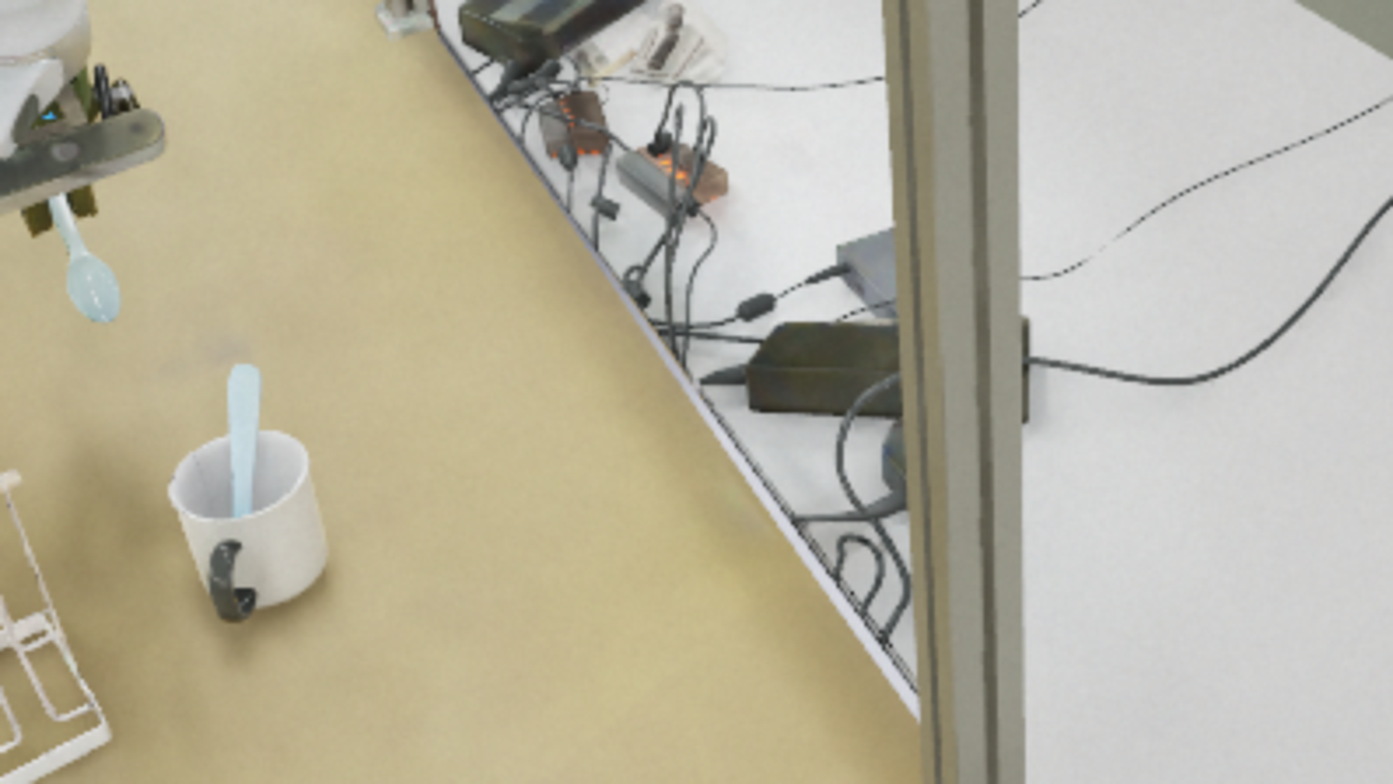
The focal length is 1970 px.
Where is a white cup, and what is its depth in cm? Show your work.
Position in the image: (278, 561)
Opposite edges: (189, 546), (314, 498)
Apparent span = sqrt((314 - 189)^2 + (546 - 498)^2) = 134 px
Actual span: about 8.8 cm
Distance from the camera = focal length * actual span / apparent span = 1970 * 8.8 / 134 = 129.4 cm
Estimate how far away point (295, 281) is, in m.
1.664
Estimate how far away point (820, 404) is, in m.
1.451
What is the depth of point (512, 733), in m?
1.213
